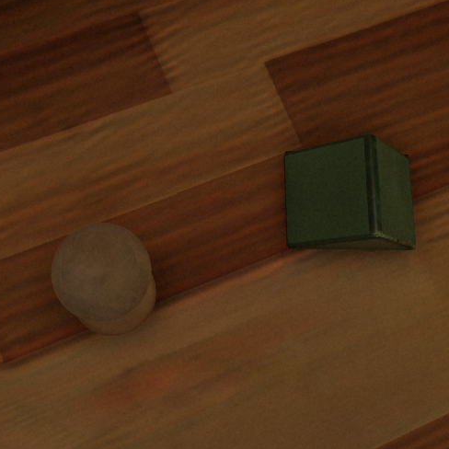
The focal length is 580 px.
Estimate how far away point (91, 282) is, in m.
0.108
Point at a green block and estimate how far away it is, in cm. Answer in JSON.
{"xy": [352, 201], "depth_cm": 16.3}
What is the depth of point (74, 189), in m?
0.173
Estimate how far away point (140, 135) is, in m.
0.178
